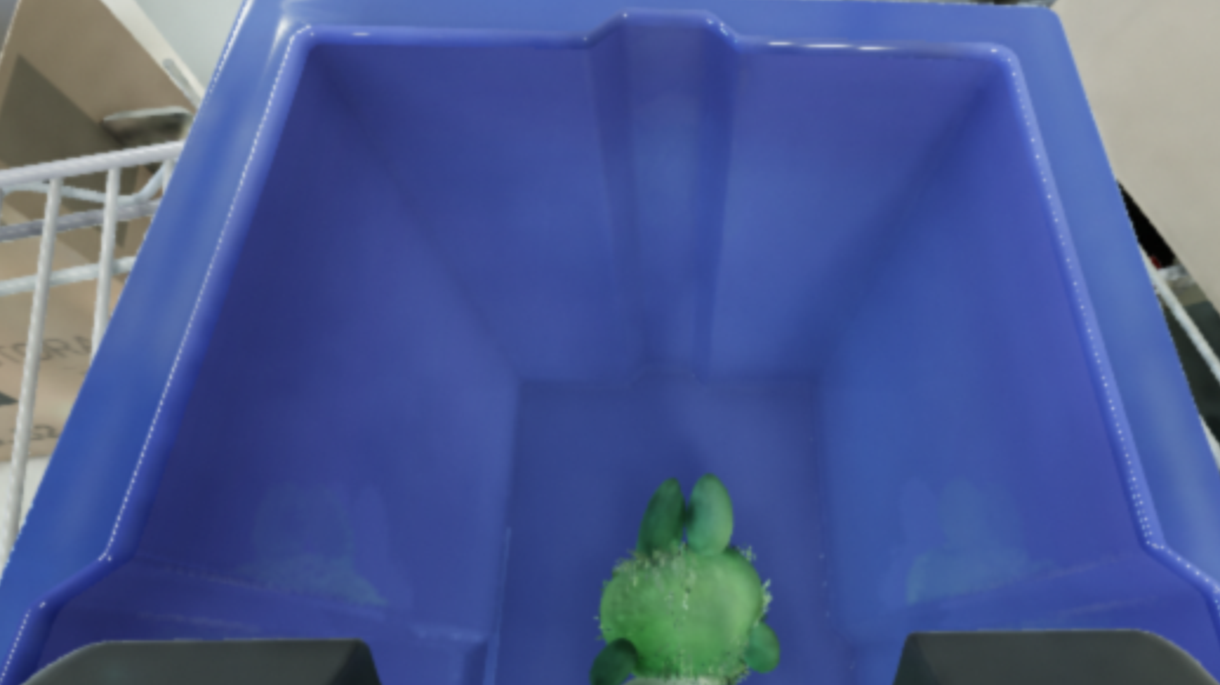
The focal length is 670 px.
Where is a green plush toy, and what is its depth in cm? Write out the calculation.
Pixel: (679, 648)
Endpoints: (600, 622), (764, 622)
Size in the image = 764 - 600 = 164 px
Actual size ≈ 4.2 cm
Depth = focal length × actual size / size in the image = 670 × 4.2 / 164 = 17.2 cm
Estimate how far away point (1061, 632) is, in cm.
4.7
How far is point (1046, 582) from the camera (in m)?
0.10
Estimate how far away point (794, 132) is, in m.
0.12
